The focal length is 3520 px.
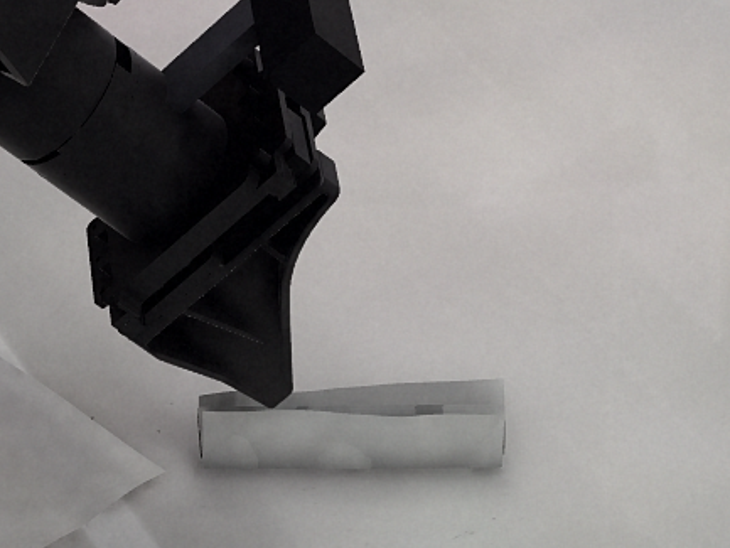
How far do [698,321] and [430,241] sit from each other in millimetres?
125

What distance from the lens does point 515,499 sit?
1.375 m

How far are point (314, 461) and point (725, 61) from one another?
0.341m

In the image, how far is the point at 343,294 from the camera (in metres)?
1.483

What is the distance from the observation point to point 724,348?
1.449 m

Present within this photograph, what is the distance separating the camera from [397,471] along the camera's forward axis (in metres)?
1.390

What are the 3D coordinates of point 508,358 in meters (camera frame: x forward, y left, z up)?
(1.446, -0.059, -0.035)

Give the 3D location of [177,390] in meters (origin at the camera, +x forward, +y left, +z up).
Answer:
(1.433, 0.076, -0.047)

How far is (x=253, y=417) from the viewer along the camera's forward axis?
4.509ft

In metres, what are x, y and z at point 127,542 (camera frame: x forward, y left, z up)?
(1.359, 0.092, -0.104)

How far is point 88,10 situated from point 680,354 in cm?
37.5

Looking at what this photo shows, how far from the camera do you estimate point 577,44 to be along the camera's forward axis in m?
1.632

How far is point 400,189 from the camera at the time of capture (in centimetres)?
154.3

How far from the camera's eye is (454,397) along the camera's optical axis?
1392mm

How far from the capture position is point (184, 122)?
127.0 cm
